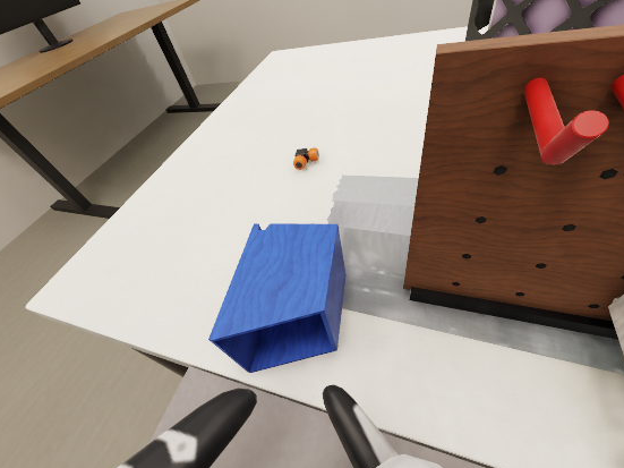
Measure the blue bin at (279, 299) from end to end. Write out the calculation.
Actual span ≈ 11.6 cm
Opposite edges: (270, 368), (287, 223)
Span in the image = √((287 − 270)² + (368 − 223)²) = 146 px
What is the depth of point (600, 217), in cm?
13.9
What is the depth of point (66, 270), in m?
0.359
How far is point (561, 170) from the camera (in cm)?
12.9
